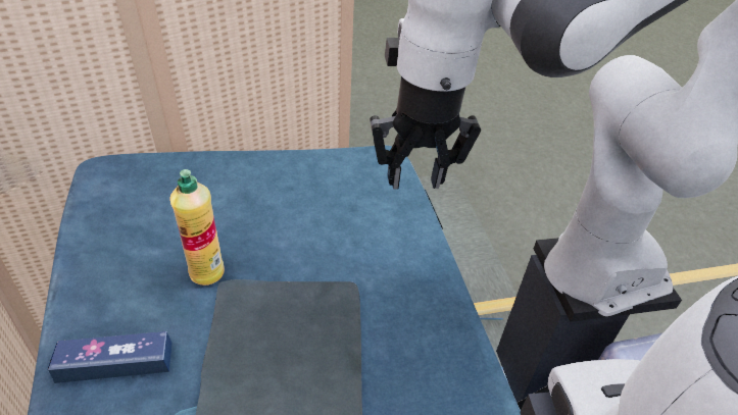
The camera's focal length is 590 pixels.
Input: camera to the dark blue box at column 135, row 358 distance pls
(a) 1780 mm
(b) 7468 mm
(c) 869 mm
(d) 3646 mm
Output: c
Input: camera to the yellow dish soap bottle at column 191, row 223 distance pls
(a) 909 mm
(b) 1777 mm
(c) 3474 mm
(d) 6792 mm
Output: a
Input: camera to the surface at column 581, row 277 distance pls
(a) 987 mm
(b) 526 mm
Output: a
Input: camera to the surface at column 618, row 83 distance pls
(a) 294 mm
(b) 416 mm
(c) 589 mm
(d) 835 mm
Output: d
Input: camera to the surface at column 205, row 104 distance pls
(a) 928 mm
(b) 649 mm
(c) 1329 mm
(d) 453 mm
Output: c
Input: camera to the surface at column 442, row 70 distance pls
(a) 267 mm
(b) 614 mm
(c) 405 mm
(d) 176 mm
Output: b
Input: Is the surface at column 244, row 121 or the surface at column 531, row 316 the nearer one?
(a) the surface at column 244, row 121
(b) the surface at column 531, row 316
Output: b
Input: How far away from the viewer does the surface at column 576, row 301 sit?
(a) 1005 mm
(b) 1725 mm
Output: a
